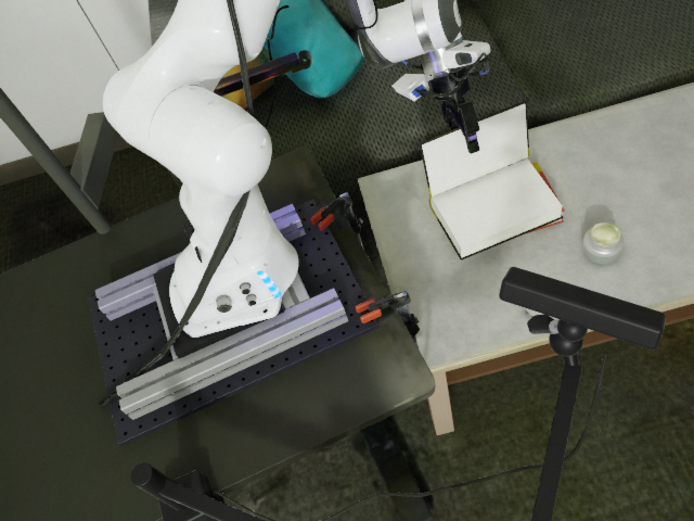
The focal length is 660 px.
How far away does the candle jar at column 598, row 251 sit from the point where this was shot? 1.4 m
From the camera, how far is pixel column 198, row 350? 1.1 m
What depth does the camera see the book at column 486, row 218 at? 1.4 m
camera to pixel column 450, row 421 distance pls 1.7 m
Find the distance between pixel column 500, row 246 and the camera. 1.5 m
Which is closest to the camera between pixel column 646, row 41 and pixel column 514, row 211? pixel column 514, row 211
